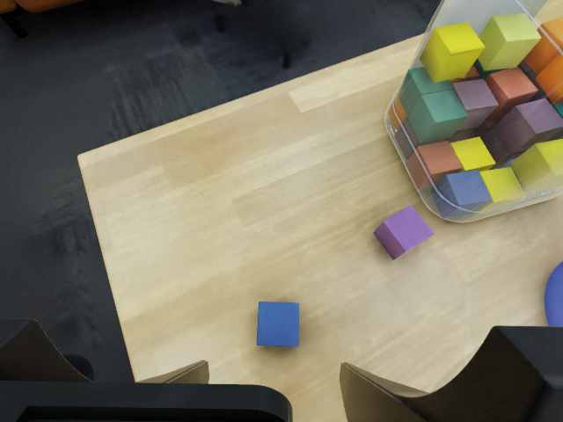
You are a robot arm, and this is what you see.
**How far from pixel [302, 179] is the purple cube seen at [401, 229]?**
about 0.087 m

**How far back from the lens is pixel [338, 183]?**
about 0.256 m

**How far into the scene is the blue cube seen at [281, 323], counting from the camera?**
about 0.188 m

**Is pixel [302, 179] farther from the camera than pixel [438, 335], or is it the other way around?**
pixel [302, 179]

